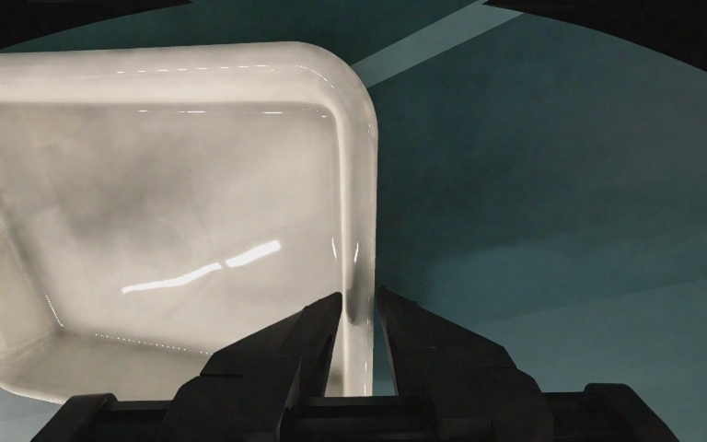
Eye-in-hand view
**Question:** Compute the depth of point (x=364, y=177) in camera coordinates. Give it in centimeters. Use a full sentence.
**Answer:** The camera is separated from point (x=364, y=177) by 12.1 centimeters.

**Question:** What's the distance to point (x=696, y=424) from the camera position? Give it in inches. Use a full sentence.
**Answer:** Looking through the camera, point (x=696, y=424) is about 7.1 inches away.

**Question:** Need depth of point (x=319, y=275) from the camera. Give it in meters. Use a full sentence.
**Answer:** The estimated depth of point (x=319, y=275) from the camera is 0.194 meters.

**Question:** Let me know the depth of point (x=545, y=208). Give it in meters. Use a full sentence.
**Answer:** From the lens, point (x=545, y=208) is about 0.154 meters away.

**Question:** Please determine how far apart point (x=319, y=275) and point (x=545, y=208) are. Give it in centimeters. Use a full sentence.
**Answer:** Point (x=319, y=275) and point (x=545, y=208) sit about 12.5 centimeters from each other.

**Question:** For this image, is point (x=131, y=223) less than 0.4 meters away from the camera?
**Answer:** yes

